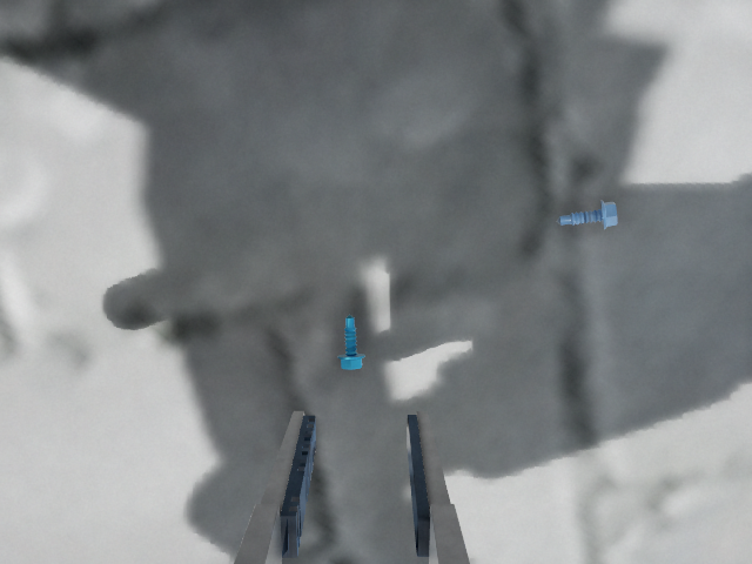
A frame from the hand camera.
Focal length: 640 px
**Question:** Alignment to the blue screw located at (349, 360), two components please: lateral and vertical. Report lengths in m.
**Answer:** left 0.005 metres, up 0.010 metres

**Question:** Robot, how far are your fingertips from pixel (595, 217)?
(A) 0.071 metres (B) 0.112 metres
**Answer:** B

**Question:** Should the hand be moved left or right to match up with pixel (617, 222)?
(A) right (B) left
**Answer:** A

**Question:** Which way must you shift to be aligned with pixel (581, 212): left or right?
(A) right (B) left
**Answer:** A

**Question:** Given the gripper's current pointing direction, how far ahead of the fingertips is the blue screw located at (349, 360)?
(A) 0.063 metres (B) 0.036 metres
**Answer:** B

